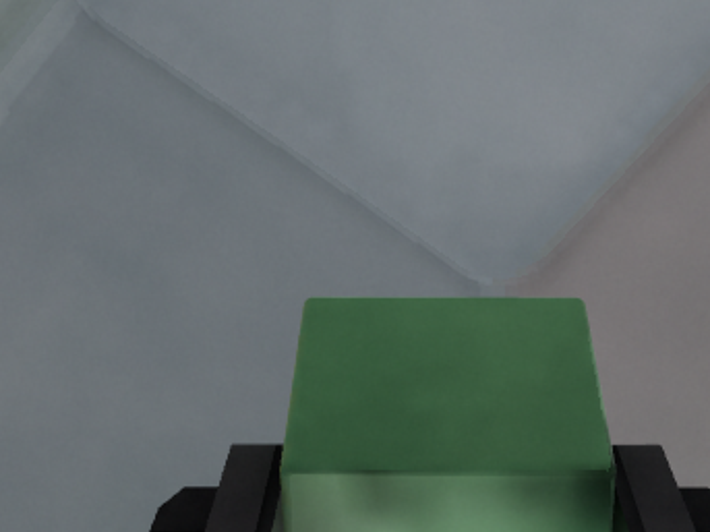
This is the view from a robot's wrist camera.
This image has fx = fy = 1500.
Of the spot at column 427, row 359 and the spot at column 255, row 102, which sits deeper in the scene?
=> The spot at column 255, row 102
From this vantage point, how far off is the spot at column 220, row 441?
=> Around 0.226 metres
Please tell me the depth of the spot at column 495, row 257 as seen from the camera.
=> Around 0.323 metres
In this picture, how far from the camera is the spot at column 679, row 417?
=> Around 0.244 metres
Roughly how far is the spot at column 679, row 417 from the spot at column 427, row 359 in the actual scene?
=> Around 0.084 metres
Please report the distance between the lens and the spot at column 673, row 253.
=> Around 0.276 metres
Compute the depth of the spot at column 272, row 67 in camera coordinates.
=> Around 0.306 metres
